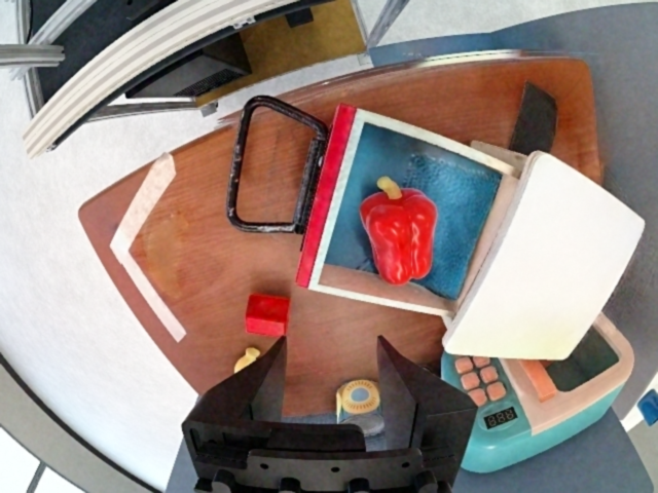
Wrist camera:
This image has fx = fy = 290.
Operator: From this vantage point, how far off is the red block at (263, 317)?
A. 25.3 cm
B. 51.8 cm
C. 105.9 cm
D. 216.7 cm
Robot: A.
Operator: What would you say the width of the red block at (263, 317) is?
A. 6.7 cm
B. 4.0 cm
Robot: B.
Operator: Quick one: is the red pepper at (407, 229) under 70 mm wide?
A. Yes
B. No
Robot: A.
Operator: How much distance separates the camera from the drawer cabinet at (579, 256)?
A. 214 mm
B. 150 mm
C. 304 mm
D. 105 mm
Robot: B.
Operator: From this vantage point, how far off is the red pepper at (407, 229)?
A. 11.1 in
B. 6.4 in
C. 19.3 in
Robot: B.
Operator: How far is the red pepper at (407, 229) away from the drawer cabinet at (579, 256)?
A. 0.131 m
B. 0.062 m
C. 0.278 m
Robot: A.
